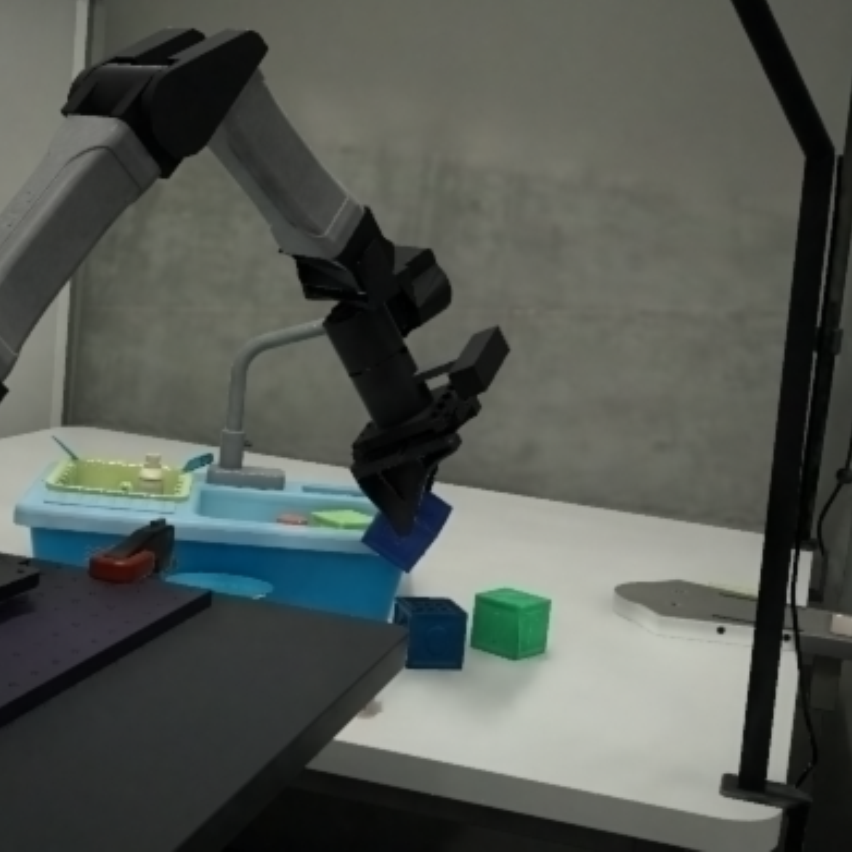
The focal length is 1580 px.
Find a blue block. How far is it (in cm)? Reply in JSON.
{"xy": [432, 513], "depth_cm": 142.2}
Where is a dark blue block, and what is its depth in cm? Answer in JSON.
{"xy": [439, 630], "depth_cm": 142.6}
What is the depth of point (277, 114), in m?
1.209
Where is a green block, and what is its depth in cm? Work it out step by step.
Location: (500, 615)
Edges: (473, 619), (548, 628)
Size in the image = √((548 - 473)² + (628 - 619)²) = 76 px
Real size ≈ 7.4 cm
Distance = focal length × real size / size in the image = 1580 × 7.4 / 76 = 153.8 cm
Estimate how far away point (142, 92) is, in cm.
109.1
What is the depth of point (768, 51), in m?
1.077
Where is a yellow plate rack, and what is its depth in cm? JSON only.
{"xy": [88, 480], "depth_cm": 168.8}
